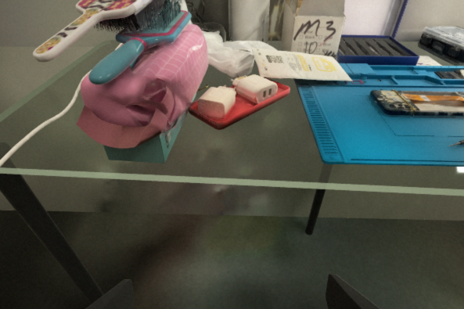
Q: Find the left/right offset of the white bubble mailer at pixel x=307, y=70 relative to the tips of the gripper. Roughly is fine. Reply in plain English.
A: The horizontal offset in the image from the tool tip to the white bubble mailer is 13 cm right.
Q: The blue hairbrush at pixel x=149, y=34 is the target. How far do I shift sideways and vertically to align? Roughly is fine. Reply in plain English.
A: The alignment correction needed for the blue hairbrush at pixel x=149, y=34 in the tool frame is 11 cm left and 13 cm up.
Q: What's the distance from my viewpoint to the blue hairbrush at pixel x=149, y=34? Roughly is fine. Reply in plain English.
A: The range from the camera to the blue hairbrush at pixel x=149, y=34 is 34 cm.
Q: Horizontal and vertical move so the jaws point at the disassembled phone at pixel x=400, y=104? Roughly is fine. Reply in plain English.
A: Getting the TCP in line with the disassembled phone at pixel x=400, y=104 takes 26 cm right and 3 cm up.
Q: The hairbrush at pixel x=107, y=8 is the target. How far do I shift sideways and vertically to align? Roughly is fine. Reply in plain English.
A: The in-plane displacement between the gripper axis and the hairbrush at pixel x=107, y=8 amounts to 15 cm left and 15 cm up.
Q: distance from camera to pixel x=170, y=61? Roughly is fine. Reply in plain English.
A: Seen from the camera, pixel x=170, y=61 lies at a depth of 31 cm.
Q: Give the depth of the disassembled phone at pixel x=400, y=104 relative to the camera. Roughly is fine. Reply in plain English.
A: The disassembled phone at pixel x=400, y=104 appears at a camera distance of 41 cm.
